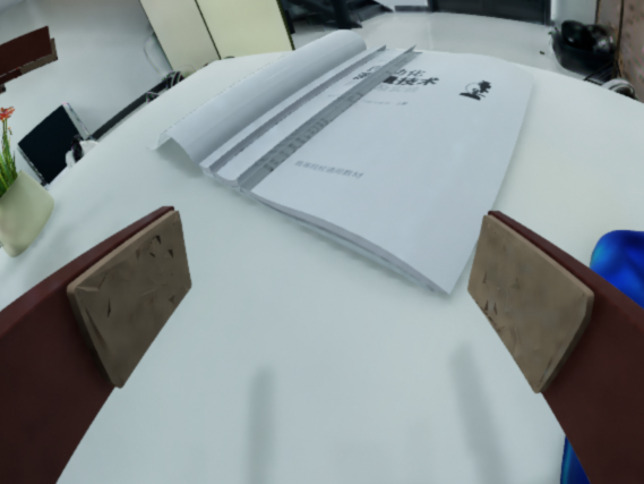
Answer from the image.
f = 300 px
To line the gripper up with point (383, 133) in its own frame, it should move 1.4 inches to the right and 1.0 inches up.
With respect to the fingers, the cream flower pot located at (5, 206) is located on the left.
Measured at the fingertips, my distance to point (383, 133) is 5.3 inches.
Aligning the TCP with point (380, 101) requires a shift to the right.
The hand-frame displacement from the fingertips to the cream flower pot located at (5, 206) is 15.6 inches to the left, 1.1 inches down and 5.6 inches forward.
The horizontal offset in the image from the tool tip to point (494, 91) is 5.2 inches to the right.
